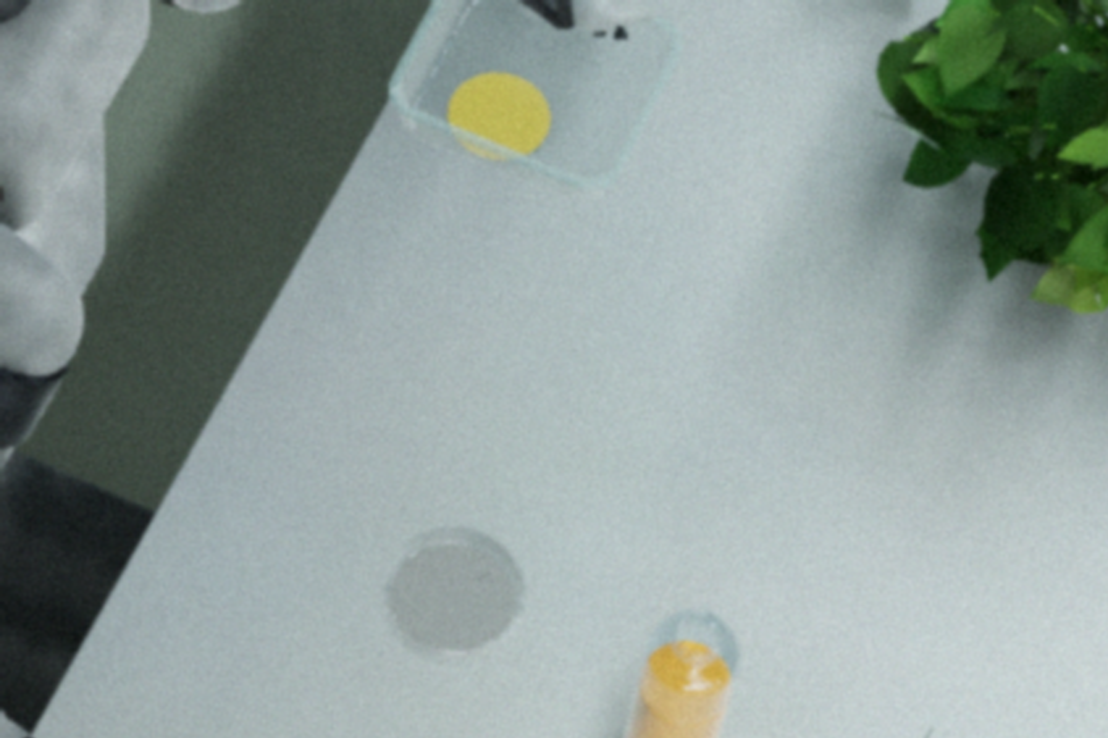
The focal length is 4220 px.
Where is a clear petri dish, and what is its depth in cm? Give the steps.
Position in the image: (463, 621)
Edges: (383, 594), (527, 594)
Span in pixels = 527 - 383 = 144 px
Actual span ≈ 10.5 cm
Depth = focal length × actual span / span in pixels = 4220 × 10.5 / 144 = 307.7 cm
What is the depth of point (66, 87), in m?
2.647
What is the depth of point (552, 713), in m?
3.054
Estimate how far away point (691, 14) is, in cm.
332.8
